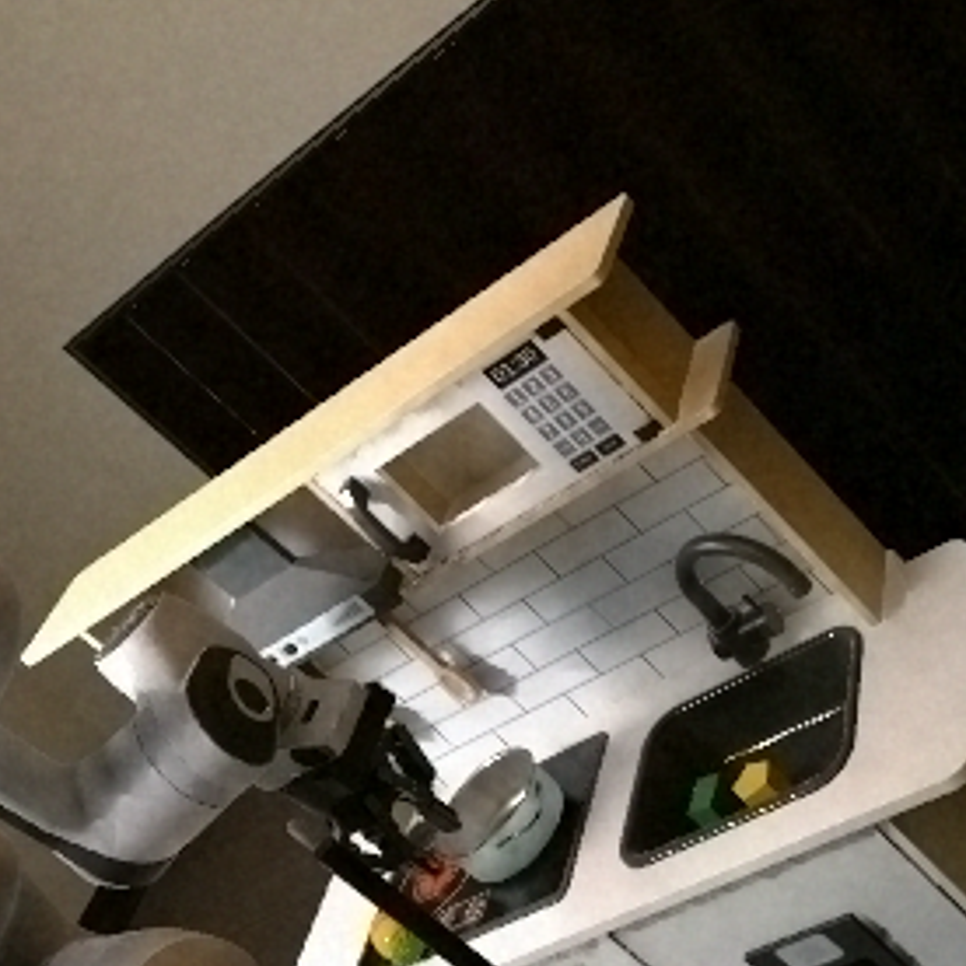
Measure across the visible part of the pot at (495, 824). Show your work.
Physical size ≈ 11.0 cm
Edges: (455, 862), (545, 771)
Size in pixels = √((545 − 455)² + (862 − 771)²) = 128 px
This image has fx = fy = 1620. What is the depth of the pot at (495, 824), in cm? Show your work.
Depth = focal length × physical size ÷ size in pixels = 1620 × 11.0 ÷ 128 = 139.2 cm
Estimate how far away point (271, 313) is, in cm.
222.8
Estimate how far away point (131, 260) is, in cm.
286.5
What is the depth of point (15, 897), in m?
0.896
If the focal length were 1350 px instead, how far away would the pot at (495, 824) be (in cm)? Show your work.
Depth = focal length × physical size ÷ size in pixels = 1350 × 11.0 ÷ 128 = 116.0 cm
